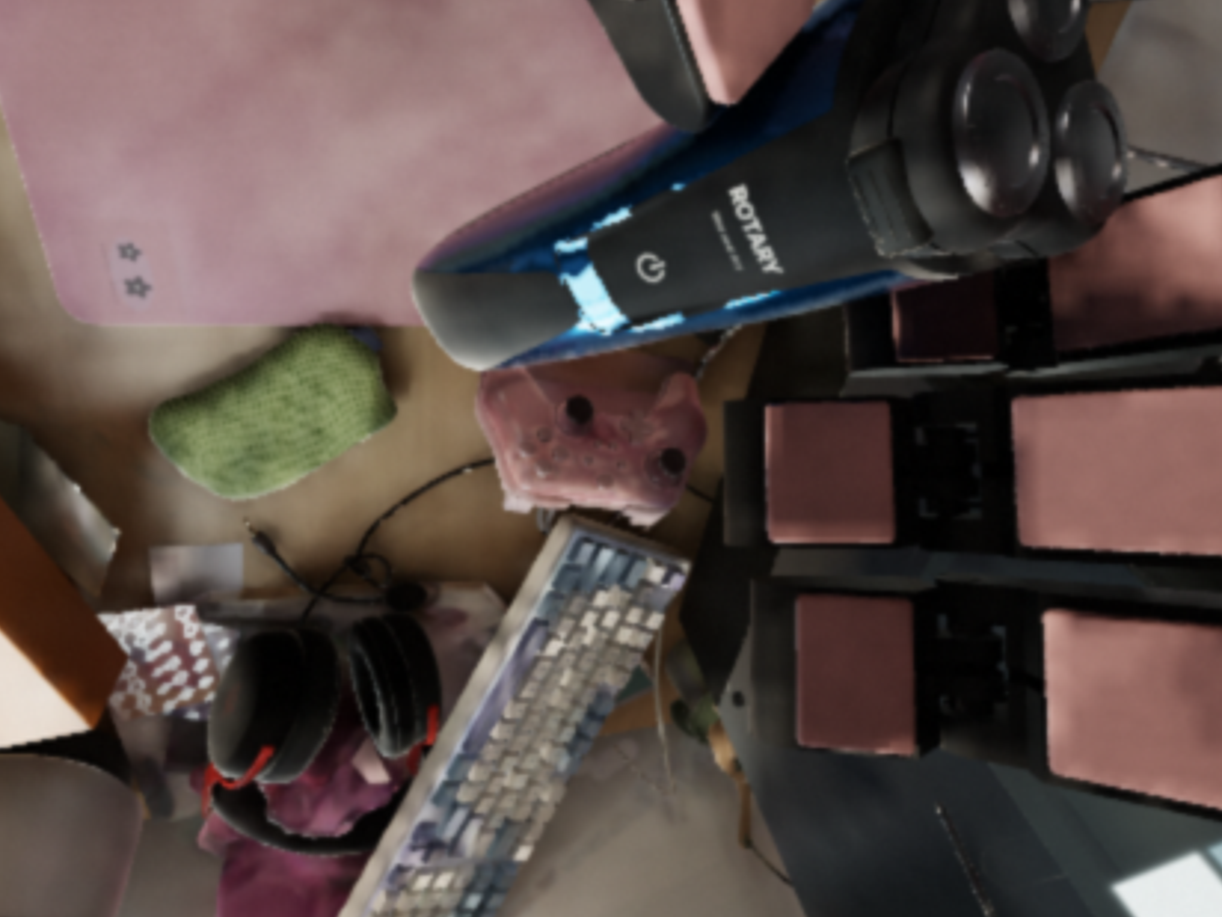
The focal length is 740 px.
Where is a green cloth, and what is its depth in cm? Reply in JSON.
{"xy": [301, 390], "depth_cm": 43.1}
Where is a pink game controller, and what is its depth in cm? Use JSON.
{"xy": [562, 446], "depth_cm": 42.6}
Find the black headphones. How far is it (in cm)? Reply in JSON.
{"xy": [395, 681], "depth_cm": 50.5}
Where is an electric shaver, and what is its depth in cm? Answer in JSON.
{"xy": [900, 185], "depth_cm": 9.4}
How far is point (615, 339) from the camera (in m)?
0.15
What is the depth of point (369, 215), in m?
0.40
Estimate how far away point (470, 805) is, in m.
0.59
